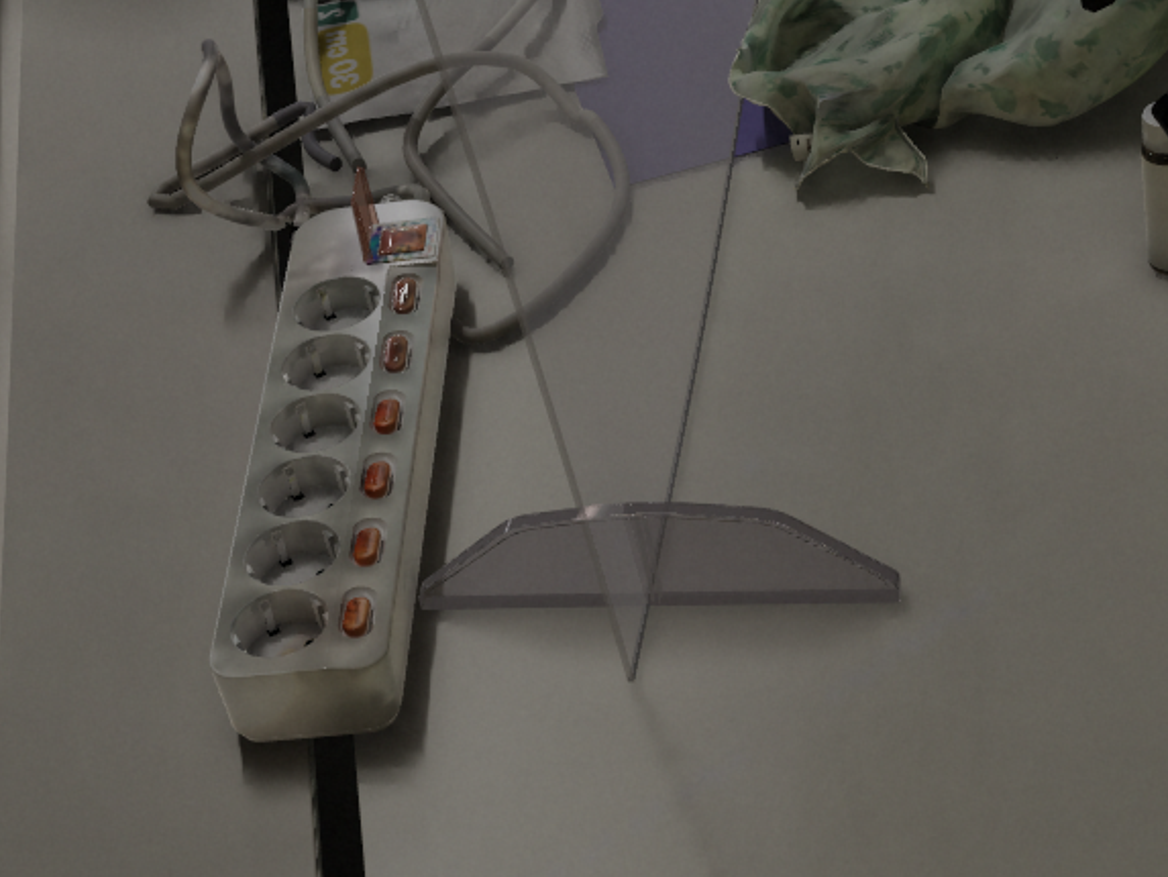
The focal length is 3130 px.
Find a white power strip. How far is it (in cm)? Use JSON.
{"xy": [274, 645], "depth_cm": 124.8}
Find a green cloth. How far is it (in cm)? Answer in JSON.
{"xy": [895, 68], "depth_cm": 143.8}
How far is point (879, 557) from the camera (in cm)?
125.7
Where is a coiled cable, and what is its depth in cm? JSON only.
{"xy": [263, 151], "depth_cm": 152.2}
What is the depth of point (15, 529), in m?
1.374
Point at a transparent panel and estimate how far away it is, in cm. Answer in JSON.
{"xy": [626, 109], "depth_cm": 128.4}
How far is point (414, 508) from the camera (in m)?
1.293
